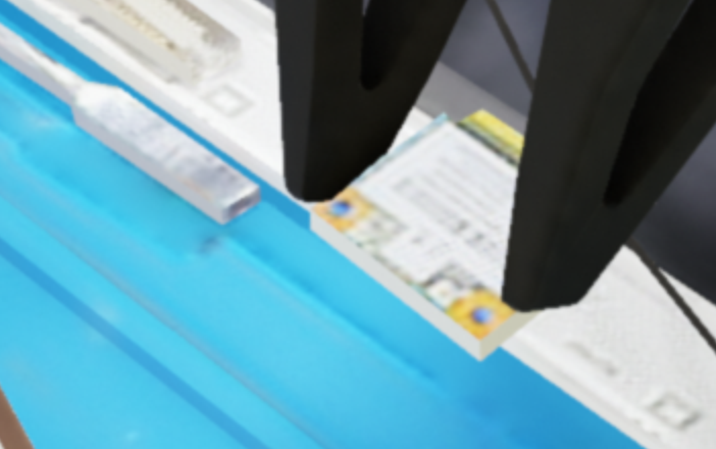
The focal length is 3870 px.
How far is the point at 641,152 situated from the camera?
455 mm

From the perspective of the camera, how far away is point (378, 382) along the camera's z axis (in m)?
0.531

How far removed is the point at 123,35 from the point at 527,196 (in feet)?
0.504

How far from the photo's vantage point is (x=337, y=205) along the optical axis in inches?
18.58

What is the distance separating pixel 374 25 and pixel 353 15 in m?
0.014

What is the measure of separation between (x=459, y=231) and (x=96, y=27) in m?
0.134

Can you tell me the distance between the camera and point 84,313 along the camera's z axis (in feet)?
1.779

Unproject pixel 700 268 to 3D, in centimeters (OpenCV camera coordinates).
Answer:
(4.8, 0.6, 54.2)

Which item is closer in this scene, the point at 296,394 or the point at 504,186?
the point at 504,186

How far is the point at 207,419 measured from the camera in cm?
52.8

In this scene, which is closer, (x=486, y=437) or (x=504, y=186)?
(x=504, y=186)

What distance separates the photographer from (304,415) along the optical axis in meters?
0.527

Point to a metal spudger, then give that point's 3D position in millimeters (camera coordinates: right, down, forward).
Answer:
[103, 105], at (-38, -18, 571)

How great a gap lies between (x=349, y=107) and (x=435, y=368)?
0.075 m

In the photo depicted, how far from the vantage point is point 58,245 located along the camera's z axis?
550 mm

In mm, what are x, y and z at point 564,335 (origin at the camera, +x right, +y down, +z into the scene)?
(29, 15, 536)

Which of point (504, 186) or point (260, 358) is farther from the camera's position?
point (260, 358)

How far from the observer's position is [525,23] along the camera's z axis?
1.915 feet
